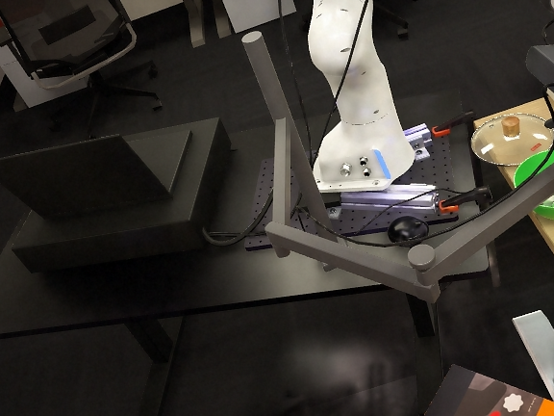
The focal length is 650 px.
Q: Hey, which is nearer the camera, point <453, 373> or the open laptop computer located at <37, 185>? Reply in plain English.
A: Point <453, 373> and the open laptop computer located at <37, 185> differ in depth, and the closer of them is point <453, 373>.
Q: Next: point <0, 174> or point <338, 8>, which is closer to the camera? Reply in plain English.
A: Between point <338, 8> and point <0, 174>, the nearer to the camera turns out to be point <338, 8>.
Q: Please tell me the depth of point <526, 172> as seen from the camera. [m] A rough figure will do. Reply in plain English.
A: The camera sees point <526, 172> at a depth of 1.2 m.
